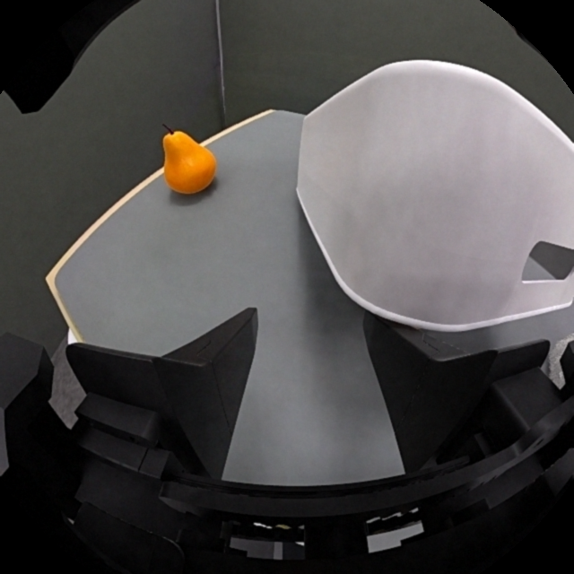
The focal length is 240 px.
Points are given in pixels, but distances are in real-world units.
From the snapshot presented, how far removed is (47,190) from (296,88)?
4.186ft

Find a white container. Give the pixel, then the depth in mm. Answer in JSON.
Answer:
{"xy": [473, 204], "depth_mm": 51}

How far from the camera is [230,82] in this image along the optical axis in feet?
3.35

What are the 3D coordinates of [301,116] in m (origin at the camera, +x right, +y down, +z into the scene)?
(0.035, -0.409, 0.468)

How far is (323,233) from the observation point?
12.5 cm

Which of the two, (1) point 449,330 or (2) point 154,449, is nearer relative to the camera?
(2) point 154,449

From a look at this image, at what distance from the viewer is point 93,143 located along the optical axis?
679 millimetres

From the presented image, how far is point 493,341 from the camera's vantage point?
0.626 feet

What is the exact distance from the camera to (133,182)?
1004mm

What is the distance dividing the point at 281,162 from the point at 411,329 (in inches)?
13.40

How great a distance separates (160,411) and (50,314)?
1438 mm

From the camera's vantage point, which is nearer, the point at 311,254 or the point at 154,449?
the point at 154,449

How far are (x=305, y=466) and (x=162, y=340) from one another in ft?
0.53

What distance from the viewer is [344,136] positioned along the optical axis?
0.09 metres

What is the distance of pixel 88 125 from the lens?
0.60m

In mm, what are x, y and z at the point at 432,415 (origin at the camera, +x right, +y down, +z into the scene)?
(41, 36, 52)

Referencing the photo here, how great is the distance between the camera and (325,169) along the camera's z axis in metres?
0.12

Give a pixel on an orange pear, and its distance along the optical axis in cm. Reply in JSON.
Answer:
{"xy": [186, 167], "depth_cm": 24.9}

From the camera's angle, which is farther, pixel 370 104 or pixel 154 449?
pixel 370 104
